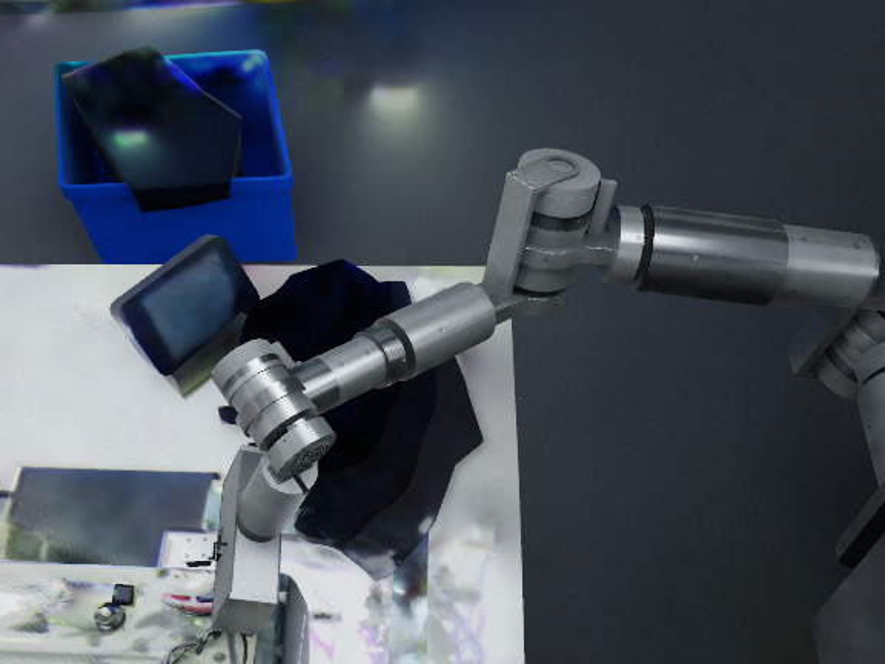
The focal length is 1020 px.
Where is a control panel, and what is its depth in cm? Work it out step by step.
Pixel: (174, 317)
Edge pixels: (141, 356), (248, 278)
Size in the image = √((248 − 141)² + (356 − 278)²) = 132 px
True size ≈ 21.7 cm
Distance from the camera = focal length × true size / size in the image = 1020 × 21.7 / 132 = 167.7 cm
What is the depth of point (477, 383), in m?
1.590
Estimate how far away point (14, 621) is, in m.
1.096
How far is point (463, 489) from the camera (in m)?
1.486
